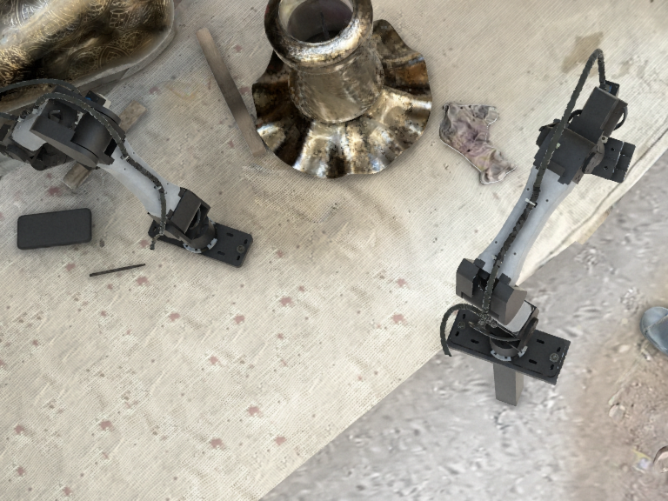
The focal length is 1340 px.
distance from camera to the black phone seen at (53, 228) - 2.63 meters
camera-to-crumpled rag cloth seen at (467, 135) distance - 2.58 meters
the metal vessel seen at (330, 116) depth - 2.52 meters
